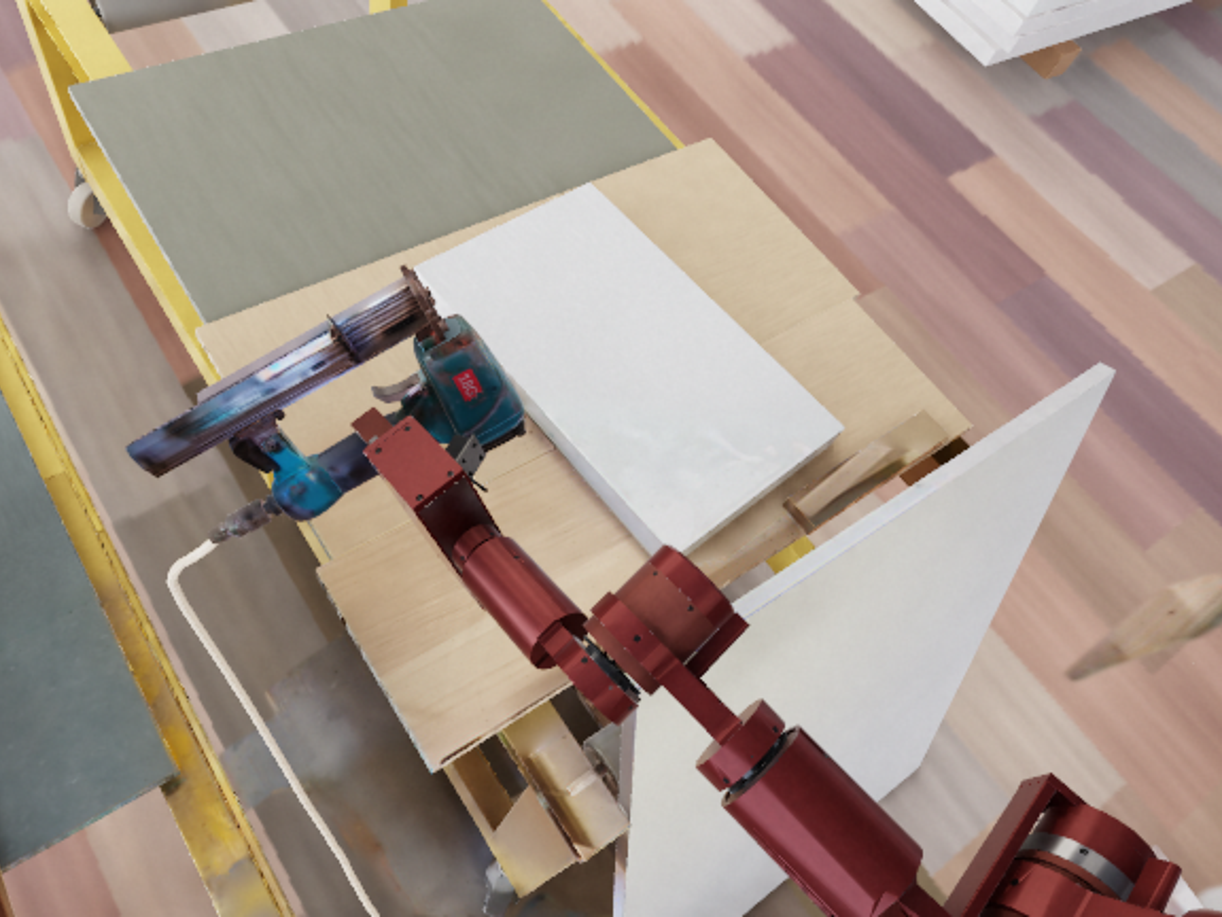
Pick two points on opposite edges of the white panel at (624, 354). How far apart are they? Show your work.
Actual span ≈ 42.3 cm
Edge pixels: (506, 222), (757, 502)
Apparent span = √((757 − 506)² + (502 − 222)²) = 376 px
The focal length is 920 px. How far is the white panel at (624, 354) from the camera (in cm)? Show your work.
Distance from the camera = focal length × actual span / apparent span = 920 × 42.3 / 376 = 103.5 cm
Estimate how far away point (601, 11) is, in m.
2.374
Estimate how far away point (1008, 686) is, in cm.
159.1
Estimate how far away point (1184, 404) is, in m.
1.997
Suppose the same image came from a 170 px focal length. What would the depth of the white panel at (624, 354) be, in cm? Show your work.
Distance from the camera = focal length × actual span / apparent span = 170 × 42.3 / 376 = 19.1 cm
